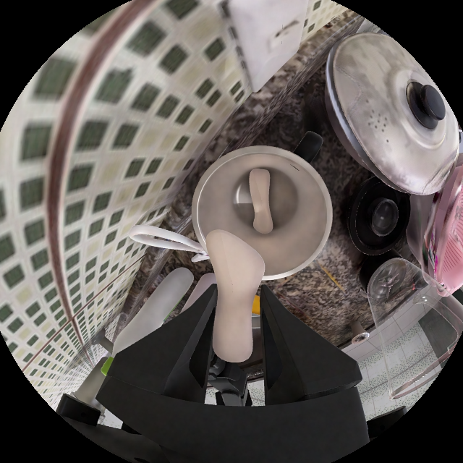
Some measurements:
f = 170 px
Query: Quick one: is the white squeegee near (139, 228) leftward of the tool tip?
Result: yes
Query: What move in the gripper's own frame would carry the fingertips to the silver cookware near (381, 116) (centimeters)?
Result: Roughly 13.7cm to the right, 13.9cm up and 6.1cm forward.
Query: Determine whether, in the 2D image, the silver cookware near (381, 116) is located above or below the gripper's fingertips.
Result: In the 2D image, the silver cookware near (381, 116) is above the gripper's fingertips.
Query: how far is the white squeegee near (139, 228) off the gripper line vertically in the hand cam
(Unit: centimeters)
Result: Go 2.5cm up.
